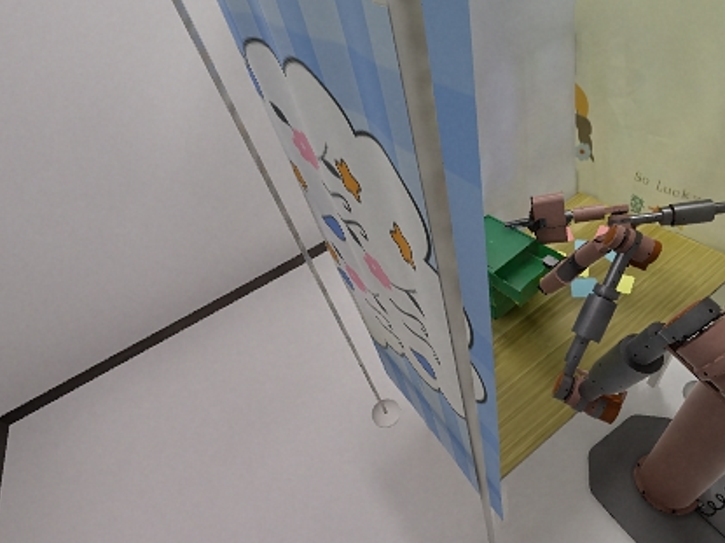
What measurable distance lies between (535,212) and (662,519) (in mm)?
1207

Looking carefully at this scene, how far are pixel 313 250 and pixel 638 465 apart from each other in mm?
2138

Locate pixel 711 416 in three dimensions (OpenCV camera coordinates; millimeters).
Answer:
(873, 358, 913)

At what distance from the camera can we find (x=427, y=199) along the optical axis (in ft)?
0.863

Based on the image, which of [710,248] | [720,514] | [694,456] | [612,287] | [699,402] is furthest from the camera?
[720,514]

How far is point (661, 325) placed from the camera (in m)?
0.548

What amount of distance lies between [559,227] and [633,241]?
352 mm

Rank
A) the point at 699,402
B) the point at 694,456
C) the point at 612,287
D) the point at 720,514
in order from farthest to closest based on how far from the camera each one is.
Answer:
the point at 720,514
the point at 694,456
the point at 699,402
the point at 612,287

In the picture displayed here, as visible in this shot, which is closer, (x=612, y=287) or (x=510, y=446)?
(x=612, y=287)

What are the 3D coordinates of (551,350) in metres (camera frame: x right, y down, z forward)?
(0.553, 0.225, 1.110)

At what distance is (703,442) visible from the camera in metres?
0.984

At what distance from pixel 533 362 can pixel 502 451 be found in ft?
0.889

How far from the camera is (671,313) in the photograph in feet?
3.541

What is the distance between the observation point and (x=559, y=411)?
0.989 m

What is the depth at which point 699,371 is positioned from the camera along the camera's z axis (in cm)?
46.1

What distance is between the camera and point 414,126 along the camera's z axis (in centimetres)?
22.8

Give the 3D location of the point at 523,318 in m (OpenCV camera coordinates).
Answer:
(0.510, 0.145, 1.208)

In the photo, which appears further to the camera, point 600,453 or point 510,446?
point 600,453

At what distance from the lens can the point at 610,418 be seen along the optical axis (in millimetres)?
758

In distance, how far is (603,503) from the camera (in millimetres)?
1398

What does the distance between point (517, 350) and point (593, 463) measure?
30.77 inches

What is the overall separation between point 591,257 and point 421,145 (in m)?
0.769

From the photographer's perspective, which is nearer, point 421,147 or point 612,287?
point 421,147
